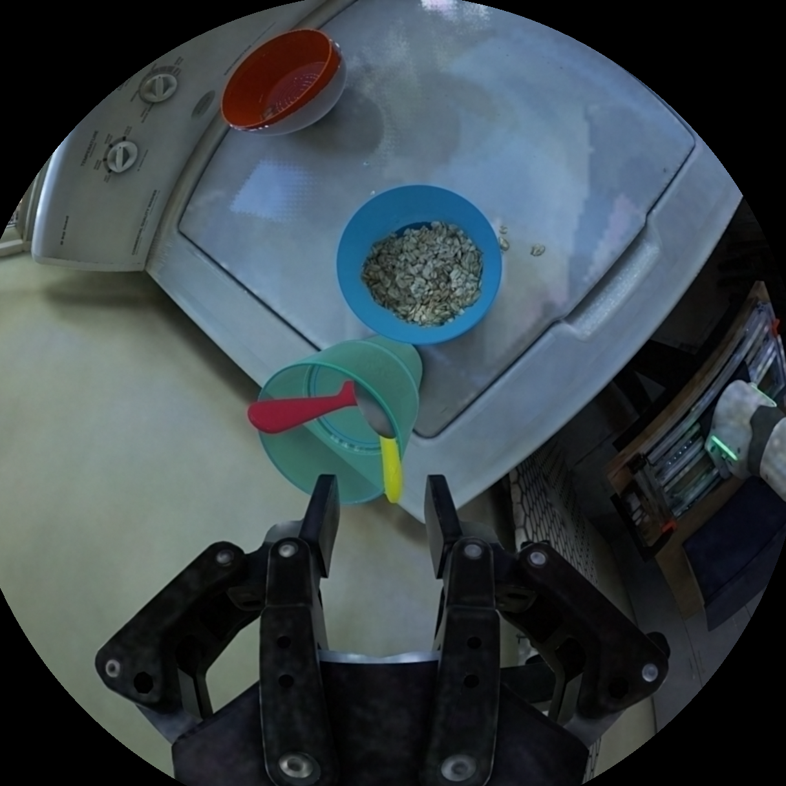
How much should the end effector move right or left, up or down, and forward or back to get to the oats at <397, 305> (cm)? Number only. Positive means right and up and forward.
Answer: [1.3, 7.0, 15.0]
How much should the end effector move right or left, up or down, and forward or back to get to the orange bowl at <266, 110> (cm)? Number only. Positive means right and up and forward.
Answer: [-11.7, 29.6, 16.7]
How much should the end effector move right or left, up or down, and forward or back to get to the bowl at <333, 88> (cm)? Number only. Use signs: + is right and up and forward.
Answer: [-3.9, 26.8, 11.6]
